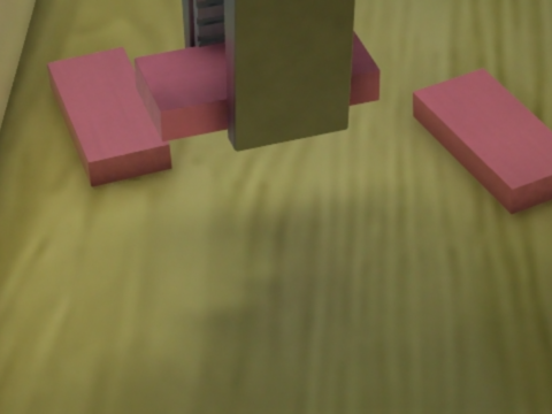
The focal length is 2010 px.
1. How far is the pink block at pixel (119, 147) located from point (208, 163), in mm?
Around 22 mm, point to point.
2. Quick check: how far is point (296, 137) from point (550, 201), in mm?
About 92 mm, straight-line.
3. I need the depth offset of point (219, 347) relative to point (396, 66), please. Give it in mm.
Approximately -81 mm.
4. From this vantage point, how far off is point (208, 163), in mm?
481 mm or so.
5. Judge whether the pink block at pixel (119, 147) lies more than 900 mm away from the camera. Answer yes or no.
No
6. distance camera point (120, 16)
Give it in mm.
Roughly 536 mm.
